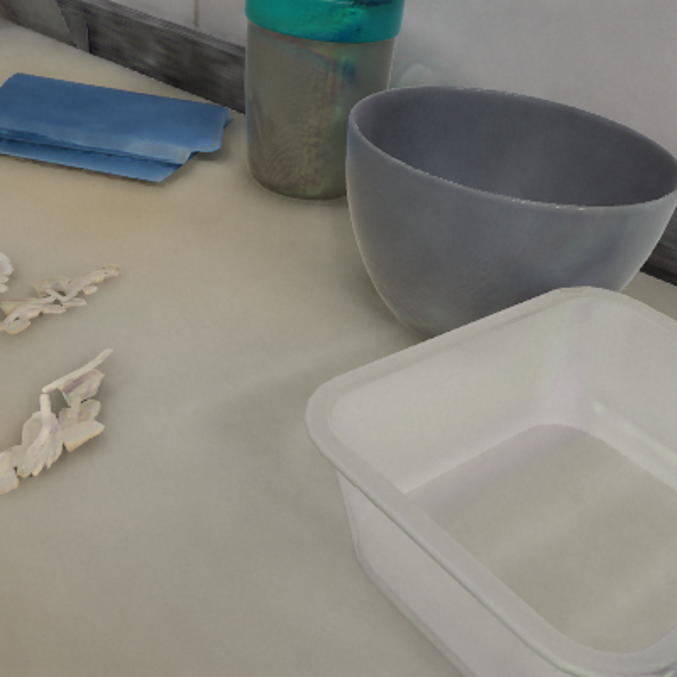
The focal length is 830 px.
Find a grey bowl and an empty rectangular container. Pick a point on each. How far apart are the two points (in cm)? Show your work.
Grey bowl: pixel (493, 202), depth ≈ 29.7 cm
Empty rectangular container: pixel (532, 471), depth ≈ 30.7 cm
Gap across the image ≈ 9.9 cm
Depth gap = 30.7 - 29.7 = 1.0 cm
Straight-line distance = sqrt(gap across the image^2 + depth gap^2) = sqrt(9.9^2 + 1.0^2) = 10.0 cm
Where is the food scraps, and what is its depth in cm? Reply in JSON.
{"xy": [34, 456], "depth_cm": 28.0}
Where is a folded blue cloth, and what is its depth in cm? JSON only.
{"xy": [97, 117], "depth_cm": 52.1}
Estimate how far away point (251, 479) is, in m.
0.289
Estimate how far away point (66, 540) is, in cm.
25.8
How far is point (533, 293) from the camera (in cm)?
32.0
